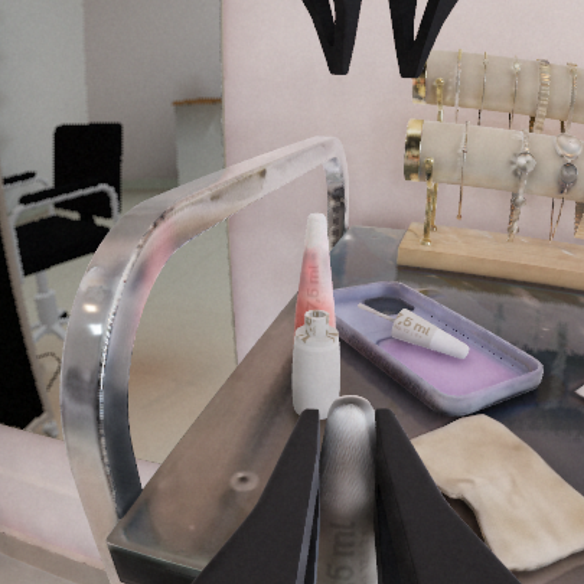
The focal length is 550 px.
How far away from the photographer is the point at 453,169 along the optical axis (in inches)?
16.72

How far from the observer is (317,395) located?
0.819ft

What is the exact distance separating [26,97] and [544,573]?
0.803 metres

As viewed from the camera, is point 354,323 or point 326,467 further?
point 354,323

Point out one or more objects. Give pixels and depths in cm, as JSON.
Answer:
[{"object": "beige wipe", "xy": [516, 508], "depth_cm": 18.6}]

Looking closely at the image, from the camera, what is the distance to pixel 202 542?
0.603ft

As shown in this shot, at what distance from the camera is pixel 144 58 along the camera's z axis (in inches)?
24.74

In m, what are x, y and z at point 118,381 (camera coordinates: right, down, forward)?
(-0.063, 0.031, 0.191)

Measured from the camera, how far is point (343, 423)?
0.323 ft

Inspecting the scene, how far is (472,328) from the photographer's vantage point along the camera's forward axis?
334mm

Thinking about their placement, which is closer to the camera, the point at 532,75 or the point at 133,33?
the point at 532,75

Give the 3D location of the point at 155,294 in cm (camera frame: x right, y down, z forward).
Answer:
(-19.0, 0.2, 75.1)

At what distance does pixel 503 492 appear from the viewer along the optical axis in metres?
0.193

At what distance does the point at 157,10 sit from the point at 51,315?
486 mm

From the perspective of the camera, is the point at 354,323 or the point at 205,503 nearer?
the point at 205,503

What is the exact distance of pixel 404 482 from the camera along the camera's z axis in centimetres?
8.0

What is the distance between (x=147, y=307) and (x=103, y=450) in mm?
596

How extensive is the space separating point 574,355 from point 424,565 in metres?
0.304
